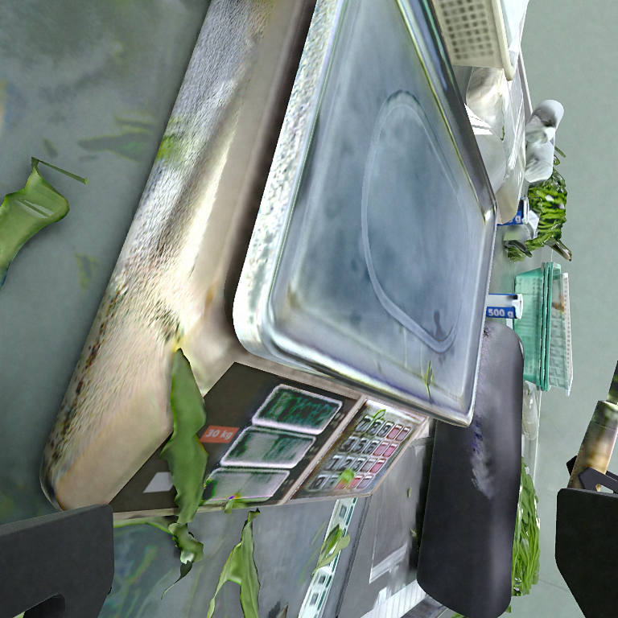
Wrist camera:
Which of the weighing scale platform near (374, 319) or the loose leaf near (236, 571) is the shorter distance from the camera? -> The weighing scale platform
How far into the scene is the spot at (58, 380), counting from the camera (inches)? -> About 7.8 inches
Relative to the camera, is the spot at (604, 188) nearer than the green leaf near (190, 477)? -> No
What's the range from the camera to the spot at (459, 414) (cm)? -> About 37.6 centimeters
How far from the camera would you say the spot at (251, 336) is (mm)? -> About 148 millimeters
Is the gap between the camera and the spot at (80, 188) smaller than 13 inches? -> Yes
